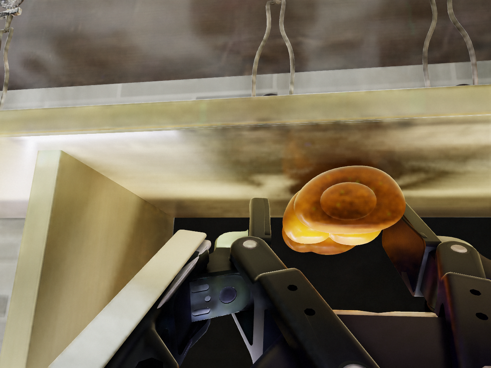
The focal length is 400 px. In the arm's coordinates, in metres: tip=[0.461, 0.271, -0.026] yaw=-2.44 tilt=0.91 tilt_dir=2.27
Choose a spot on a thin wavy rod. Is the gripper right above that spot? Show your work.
Thin wavy rod: pixel (462, 29)
Where the gripper would land: (324, 197)
Error right in the picture ≈ 0.081 m
Error up in the picture ≈ -0.015 m (as if seen from straight overhead; perspective puts the point's pixel above the landing spot)
Picture right, in the arm's axes = (cos(yaw), sin(yaw)) = (cos(-2.44), sin(-2.44)) = (-0.764, -0.645)
Picture up, in the arm's axes = (-sin(yaw), cos(yaw)) = (0.645, -0.764)
Move = error right × picture right + error up × picture up = 0.081 × (-0.764, -0.645) + (-0.015) × (0.645, -0.764) = (-0.072, -0.041) m
New position = tip + move = (0.461, 0.271) + (-0.072, -0.041) = (0.389, 0.230) m
Length of the move = √((-0.072)² + (-0.041)²) = 0.083 m
Lined up (within 0.02 m)? 0.083 ≥ 0.02, so no
